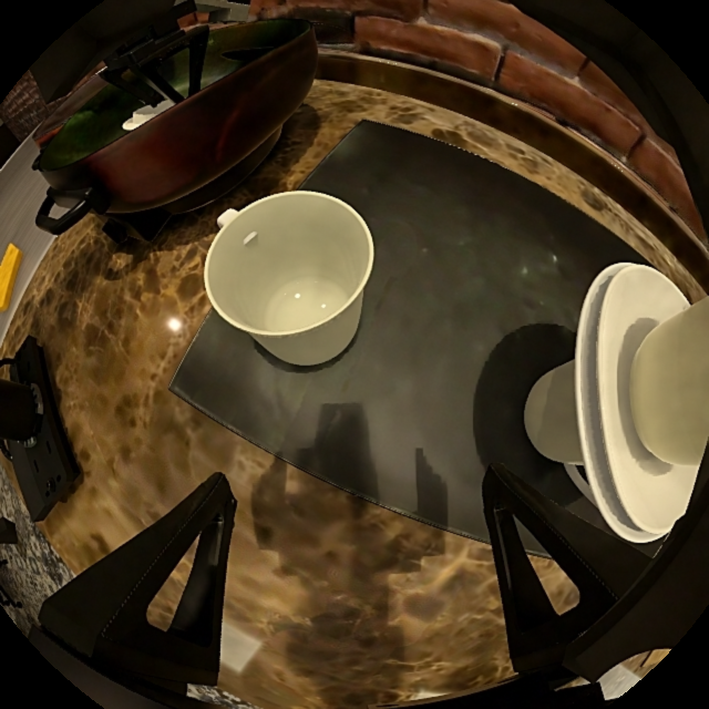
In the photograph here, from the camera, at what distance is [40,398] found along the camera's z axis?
0.613 ft

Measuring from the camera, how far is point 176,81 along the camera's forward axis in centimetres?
26.4

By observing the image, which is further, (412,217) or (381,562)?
(412,217)

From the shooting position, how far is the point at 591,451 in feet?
0.322

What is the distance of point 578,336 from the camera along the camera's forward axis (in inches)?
4.10

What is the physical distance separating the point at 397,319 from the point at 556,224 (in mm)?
237

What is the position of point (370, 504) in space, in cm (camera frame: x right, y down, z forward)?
(1.2, 11.2, 20.3)

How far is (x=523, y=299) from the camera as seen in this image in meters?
0.240

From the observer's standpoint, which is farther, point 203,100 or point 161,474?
point 161,474

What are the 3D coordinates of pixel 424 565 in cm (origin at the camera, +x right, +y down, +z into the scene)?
(5.5, 16.5, 18.9)

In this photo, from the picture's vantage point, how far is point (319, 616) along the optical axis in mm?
176

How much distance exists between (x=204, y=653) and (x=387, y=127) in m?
0.464

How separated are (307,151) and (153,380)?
30.3cm

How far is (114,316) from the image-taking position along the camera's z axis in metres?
0.243

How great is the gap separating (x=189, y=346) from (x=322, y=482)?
15.6 cm

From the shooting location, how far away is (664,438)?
0.077 m

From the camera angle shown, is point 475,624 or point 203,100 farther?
point 475,624
